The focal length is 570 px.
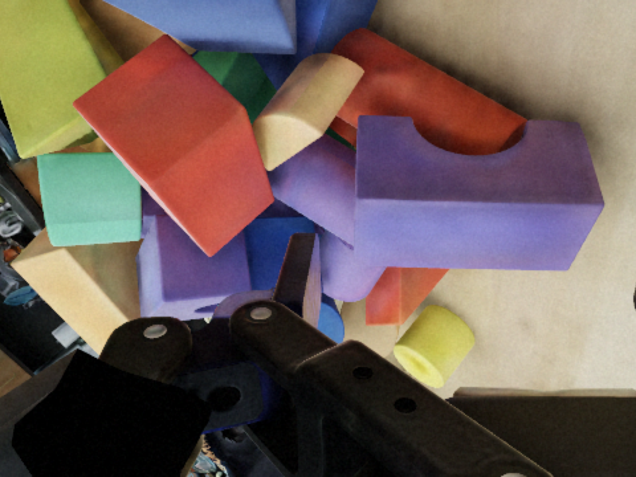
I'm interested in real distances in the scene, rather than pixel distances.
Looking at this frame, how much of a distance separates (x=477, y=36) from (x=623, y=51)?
0.05m

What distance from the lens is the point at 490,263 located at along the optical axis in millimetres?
195

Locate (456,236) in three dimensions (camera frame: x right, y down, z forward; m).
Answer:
(0.045, -0.001, 0.184)

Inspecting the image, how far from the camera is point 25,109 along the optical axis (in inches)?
7.83

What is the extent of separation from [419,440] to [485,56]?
165mm

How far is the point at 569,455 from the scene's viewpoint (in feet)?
0.25

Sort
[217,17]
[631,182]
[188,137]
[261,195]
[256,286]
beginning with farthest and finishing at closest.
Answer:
1. [256,286]
2. [261,195]
3. [631,182]
4. [188,137]
5. [217,17]

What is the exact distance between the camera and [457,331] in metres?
0.33

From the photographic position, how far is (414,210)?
0.575ft

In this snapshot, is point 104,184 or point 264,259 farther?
point 264,259

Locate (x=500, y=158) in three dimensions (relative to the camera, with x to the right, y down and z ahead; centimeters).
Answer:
(5.9, -2.6, 18.1)

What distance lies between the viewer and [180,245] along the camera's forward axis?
243 millimetres

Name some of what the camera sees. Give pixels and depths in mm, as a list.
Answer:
- purple block [471,223]: 178 mm
- red block [142,107]: 173 mm

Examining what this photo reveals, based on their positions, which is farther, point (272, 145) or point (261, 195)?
point (261, 195)

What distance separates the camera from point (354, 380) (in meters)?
0.08

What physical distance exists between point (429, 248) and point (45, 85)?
14.1 centimetres

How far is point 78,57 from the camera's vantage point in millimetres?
201
